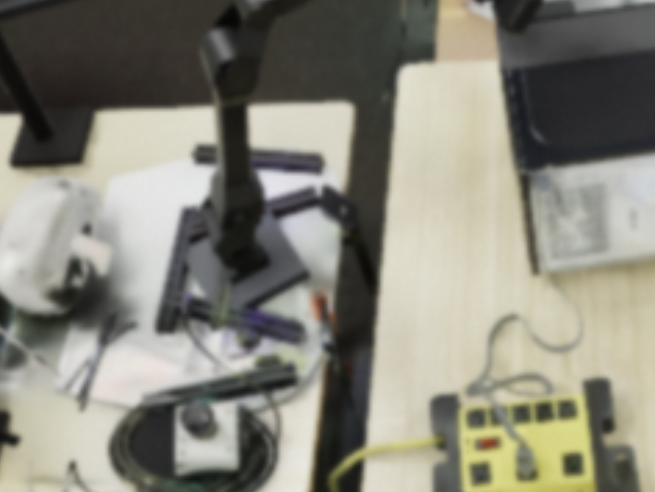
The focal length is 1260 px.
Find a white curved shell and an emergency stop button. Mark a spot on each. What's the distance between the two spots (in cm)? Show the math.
White curved shell: pixel (54, 248), depth ≈ 171.8 cm
Emergency stop button: pixel (195, 426), depth ≈ 152.3 cm
Difference across the image ≈ 30.3 cm
Depth difference = 171.8 − 152.3 = 19.5 cm
Straight-line distance = √(difference across the image² + depth difference²) = √(30.3² + 19.5²) = 36.0 cm
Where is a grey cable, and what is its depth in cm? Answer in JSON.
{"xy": [481, 379], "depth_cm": 148.2}
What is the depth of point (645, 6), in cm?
173.2
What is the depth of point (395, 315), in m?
1.745
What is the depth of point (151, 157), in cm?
200.9
